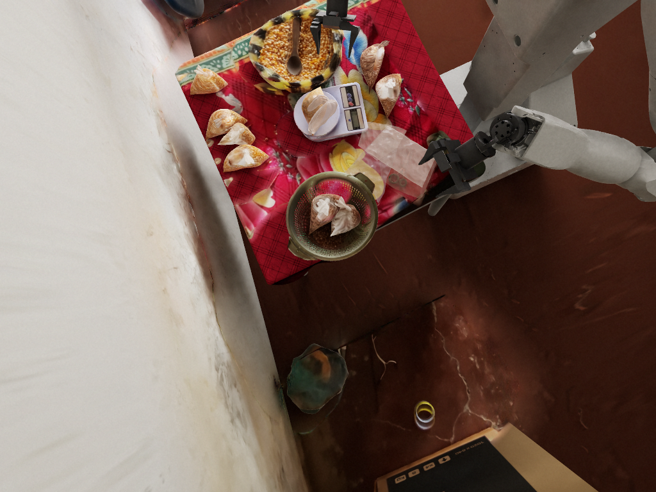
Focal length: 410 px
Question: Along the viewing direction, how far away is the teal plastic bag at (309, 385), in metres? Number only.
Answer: 1.78

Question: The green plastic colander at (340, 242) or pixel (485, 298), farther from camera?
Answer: pixel (485, 298)

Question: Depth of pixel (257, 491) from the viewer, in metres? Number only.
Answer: 1.26

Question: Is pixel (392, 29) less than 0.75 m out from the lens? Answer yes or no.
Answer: No

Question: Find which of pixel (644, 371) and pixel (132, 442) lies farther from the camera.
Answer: pixel (644, 371)

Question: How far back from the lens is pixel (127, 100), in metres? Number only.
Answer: 1.16

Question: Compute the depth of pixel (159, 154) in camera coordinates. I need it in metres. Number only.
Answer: 1.28

